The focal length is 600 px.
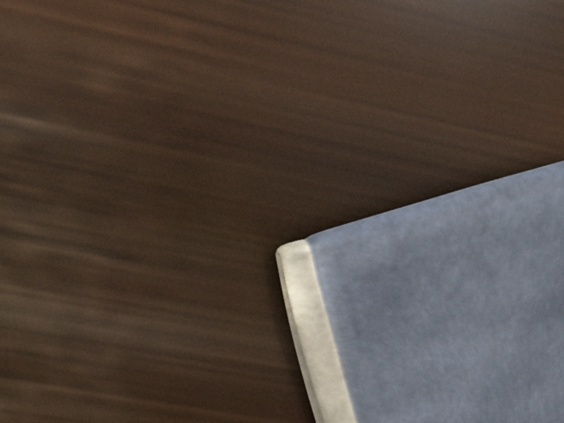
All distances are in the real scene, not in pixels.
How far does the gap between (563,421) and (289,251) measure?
0.495 ft

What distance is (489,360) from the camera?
266 mm

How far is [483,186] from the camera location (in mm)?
257

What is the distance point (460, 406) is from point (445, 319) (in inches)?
1.65

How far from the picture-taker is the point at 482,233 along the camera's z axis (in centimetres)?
25.6

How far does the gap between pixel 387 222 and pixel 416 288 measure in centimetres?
3.2

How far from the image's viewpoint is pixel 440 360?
263mm

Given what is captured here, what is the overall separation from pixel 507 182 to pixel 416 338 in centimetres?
7.8

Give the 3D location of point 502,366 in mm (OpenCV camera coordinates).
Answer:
(98, 69, 267)

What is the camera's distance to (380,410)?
0.26 metres

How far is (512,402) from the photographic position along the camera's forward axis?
0.885 feet

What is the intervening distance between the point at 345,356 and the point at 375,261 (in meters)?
0.04

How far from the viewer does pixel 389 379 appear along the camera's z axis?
261 millimetres

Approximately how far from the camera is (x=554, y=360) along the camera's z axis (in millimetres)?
269

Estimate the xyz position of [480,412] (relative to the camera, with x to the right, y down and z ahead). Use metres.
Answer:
(0.089, 0.090, 0.269)

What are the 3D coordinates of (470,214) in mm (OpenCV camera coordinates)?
(80, 1, 254)

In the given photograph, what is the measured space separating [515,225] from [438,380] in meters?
0.08

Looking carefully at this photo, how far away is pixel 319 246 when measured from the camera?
0.25m
